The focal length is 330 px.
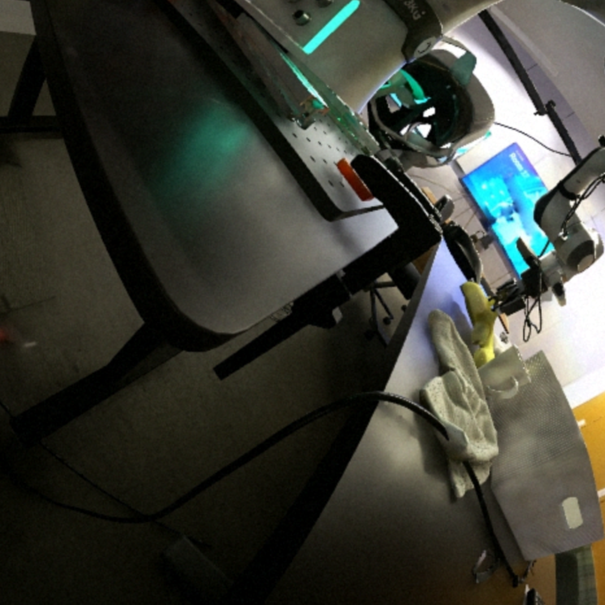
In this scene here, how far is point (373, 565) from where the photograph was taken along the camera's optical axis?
169mm

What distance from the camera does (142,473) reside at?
70.4 centimetres

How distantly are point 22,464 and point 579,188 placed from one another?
1.358 metres

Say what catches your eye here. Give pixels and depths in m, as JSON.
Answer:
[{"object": "yellow cloth", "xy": [478, 300], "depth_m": 0.730}, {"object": "grey cloth", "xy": [462, 397], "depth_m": 0.387}, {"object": "black cable", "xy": [297, 422], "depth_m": 0.265}, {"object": "vr headset", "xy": [458, 98], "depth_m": 0.375}]

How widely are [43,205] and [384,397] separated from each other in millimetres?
1115

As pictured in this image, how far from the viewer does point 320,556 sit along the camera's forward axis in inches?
5.79

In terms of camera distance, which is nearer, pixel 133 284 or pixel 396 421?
pixel 133 284

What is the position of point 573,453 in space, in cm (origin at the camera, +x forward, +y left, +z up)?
(32.9, -39.2, -22.1)

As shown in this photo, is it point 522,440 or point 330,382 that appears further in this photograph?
point 330,382

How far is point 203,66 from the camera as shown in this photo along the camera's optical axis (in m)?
0.213

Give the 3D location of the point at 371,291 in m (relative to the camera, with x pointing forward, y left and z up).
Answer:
(2.119, -0.453, 0.071)

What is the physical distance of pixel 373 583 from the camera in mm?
159

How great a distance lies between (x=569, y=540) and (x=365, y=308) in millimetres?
1939

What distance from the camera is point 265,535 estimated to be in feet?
2.806

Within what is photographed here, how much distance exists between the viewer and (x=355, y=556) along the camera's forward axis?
0.164 m

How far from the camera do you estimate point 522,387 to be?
0.566 meters

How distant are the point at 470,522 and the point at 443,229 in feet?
5.195

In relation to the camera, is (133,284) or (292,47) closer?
(133,284)
